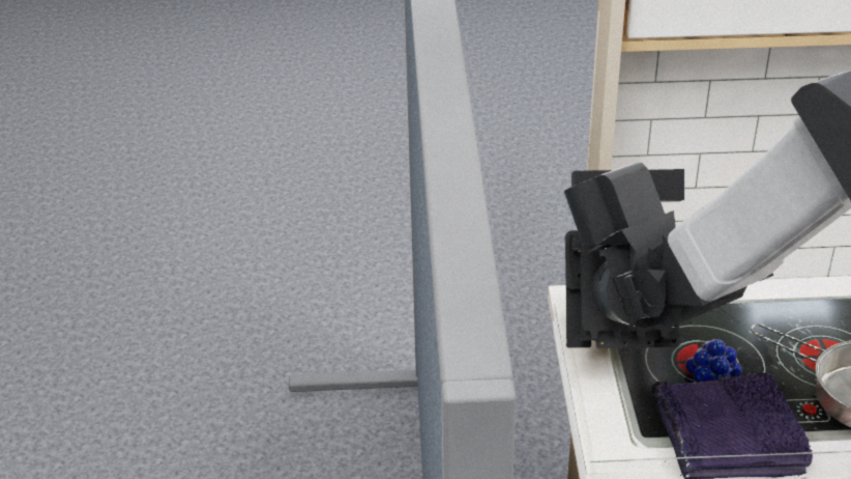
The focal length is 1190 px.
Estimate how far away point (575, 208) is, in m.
0.91
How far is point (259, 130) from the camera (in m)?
2.76
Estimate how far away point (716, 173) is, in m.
1.12
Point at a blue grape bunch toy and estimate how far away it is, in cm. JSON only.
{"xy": [707, 364], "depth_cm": 105.8}
